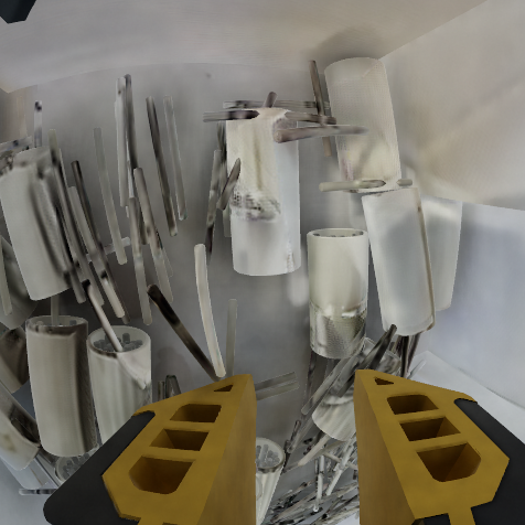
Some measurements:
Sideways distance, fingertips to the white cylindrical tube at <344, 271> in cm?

1.2 cm to the right

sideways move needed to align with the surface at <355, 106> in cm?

1.5 cm to the right

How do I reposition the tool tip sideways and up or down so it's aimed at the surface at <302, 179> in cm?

0.1 cm to the left, then 5.5 cm up

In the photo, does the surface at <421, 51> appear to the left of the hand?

no

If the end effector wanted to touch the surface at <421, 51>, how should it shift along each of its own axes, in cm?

3.8 cm to the right, then 10.4 cm up, then 3.6 cm forward

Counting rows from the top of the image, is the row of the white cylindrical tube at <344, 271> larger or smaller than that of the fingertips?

smaller

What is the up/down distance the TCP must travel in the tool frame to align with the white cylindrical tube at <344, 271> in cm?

3.0 cm up

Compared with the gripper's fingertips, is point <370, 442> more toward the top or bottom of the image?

bottom

